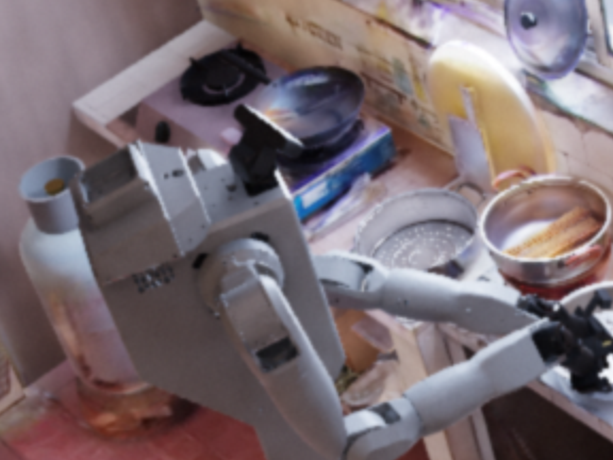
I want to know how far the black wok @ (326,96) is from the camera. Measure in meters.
4.76
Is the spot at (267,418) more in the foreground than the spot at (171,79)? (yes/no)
Yes
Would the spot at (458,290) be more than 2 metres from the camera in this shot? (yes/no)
Yes
